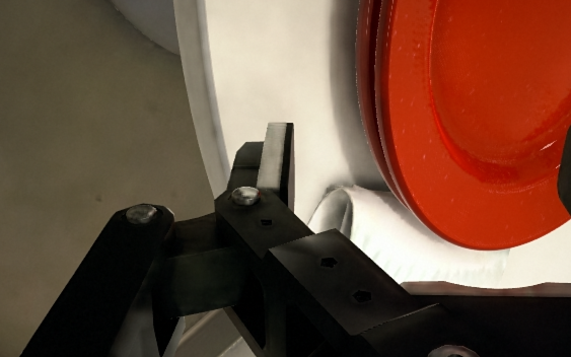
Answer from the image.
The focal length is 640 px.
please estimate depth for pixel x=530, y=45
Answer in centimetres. ~32 centimeters
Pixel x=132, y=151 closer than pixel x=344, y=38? No
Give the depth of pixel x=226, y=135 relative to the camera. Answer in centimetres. ~26 centimeters
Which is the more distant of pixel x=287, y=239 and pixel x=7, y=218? Pixel x=7, y=218
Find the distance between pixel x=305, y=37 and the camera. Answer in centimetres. ~26 centimeters
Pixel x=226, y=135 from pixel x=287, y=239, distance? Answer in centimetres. ~16 centimeters
